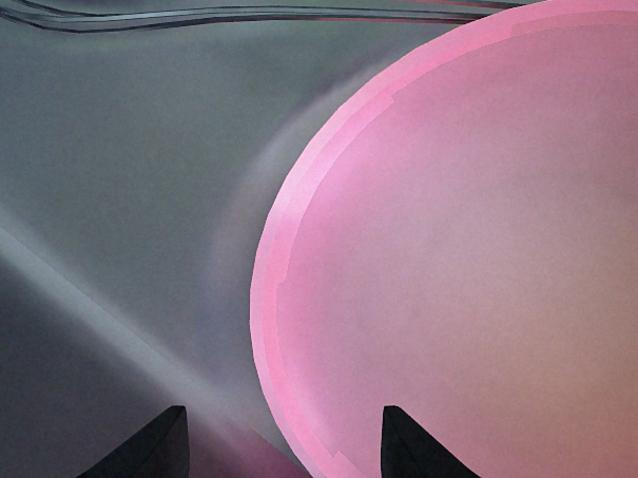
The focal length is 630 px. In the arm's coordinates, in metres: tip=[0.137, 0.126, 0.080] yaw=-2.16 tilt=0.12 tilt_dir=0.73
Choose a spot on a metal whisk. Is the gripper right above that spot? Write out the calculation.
Metal whisk: at (405, 16)
Where the gripper would land: (325, 250)
Error right in the picture: about 0.022 m
Error up in the picture: about 0.075 m
Picture right, in the arm's axes = (cos(yaw), sin(yaw)) = (cos(-2.16), sin(-2.16)) = (-0.556, -0.831)
Picture up, in the arm's axes = (-sin(yaw), cos(yaw)) = (0.831, -0.556)
Move = error right * picture right + error up * picture up = 0.022 * (-0.556, -0.831) + 0.075 * (0.831, -0.556) = (0.050, -0.060) m
Target = tip + move = (0.137, 0.126) + (0.050, -0.060) = (0.187, 0.066) m
Distance to move = sqrt(0.050^2 + (-0.060)^2) = 0.078 m
Lined up (within 0.02 m)? 0.078 >= 0.02, so no
